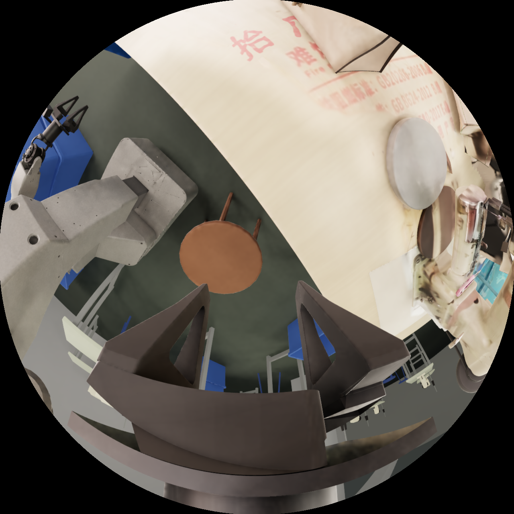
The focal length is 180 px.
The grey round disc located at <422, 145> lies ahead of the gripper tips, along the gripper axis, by 170 millimeters.
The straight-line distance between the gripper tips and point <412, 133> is 368 millimeters.
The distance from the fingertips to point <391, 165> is 308 millimeters.
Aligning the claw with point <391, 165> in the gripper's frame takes 233 millimeters right and 98 millimeters up.
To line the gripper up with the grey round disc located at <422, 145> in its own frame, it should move 309 millimeters right and 159 millimeters up.
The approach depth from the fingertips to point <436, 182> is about 170 millimeters.
